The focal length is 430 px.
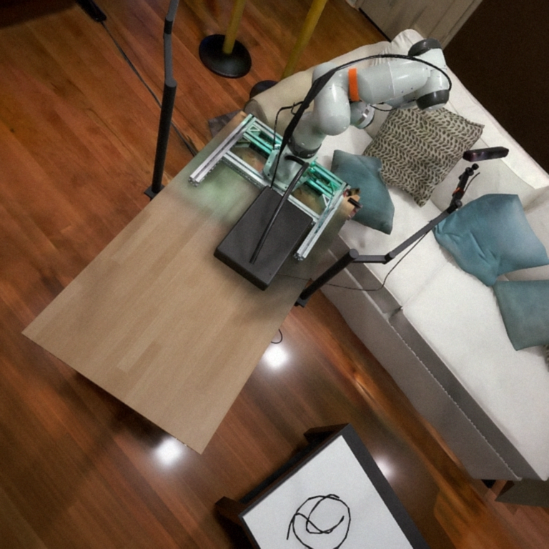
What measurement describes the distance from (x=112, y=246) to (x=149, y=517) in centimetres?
115.9

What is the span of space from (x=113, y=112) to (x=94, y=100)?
0.123 m

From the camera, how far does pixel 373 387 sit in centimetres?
230.7

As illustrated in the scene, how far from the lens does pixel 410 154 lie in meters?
2.054

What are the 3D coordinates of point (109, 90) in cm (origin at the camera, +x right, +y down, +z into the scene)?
(-95.2, -105.9, 246.6)

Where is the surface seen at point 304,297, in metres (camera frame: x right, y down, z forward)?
(0.107, 0.084, 1.543)

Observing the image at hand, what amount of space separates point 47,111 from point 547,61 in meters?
3.091

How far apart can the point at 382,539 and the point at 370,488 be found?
0.573 feet

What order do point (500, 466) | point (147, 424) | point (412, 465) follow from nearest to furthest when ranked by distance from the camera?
point (147, 424) → point (500, 466) → point (412, 465)

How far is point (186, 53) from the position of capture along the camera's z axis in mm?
2757

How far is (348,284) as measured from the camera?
2.177 metres

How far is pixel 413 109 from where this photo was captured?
6.555 ft

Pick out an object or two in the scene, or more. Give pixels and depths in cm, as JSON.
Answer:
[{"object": "belt post", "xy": [219, 61], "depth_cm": 277.4}, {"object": "blue pillow", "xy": [509, 246], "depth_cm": 200.8}]

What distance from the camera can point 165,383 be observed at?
1273 millimetres

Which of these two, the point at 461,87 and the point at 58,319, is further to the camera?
the point at 461,87

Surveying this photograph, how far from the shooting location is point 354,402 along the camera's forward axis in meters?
2.240

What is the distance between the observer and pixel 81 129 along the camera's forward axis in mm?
2317

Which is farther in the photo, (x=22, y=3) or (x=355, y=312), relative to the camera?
(x=22, y=3)
